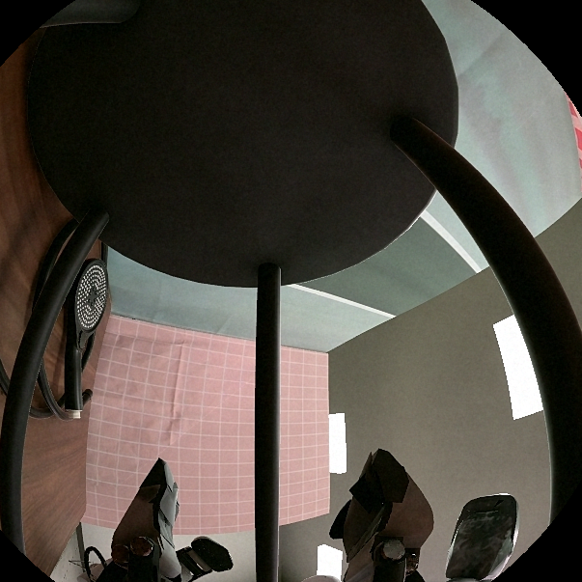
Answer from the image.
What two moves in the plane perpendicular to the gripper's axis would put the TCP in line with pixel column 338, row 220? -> right: 5.4 cm, up: 11.9 cm
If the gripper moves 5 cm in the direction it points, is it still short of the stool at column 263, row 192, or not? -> yes
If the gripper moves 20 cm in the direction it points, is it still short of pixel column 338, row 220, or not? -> no
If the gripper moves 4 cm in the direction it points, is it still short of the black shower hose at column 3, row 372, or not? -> no
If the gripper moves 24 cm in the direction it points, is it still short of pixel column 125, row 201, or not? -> no
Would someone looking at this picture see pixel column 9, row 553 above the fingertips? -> no
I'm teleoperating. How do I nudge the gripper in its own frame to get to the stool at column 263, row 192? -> left: 0.2 cm, up: 13.6 cm, forward: 9.5 cm
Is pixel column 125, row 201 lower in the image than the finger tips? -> no
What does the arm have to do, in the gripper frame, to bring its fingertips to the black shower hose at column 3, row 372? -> left: 22.5 cm, up: 1.6 cm, forward: 1.8 cm
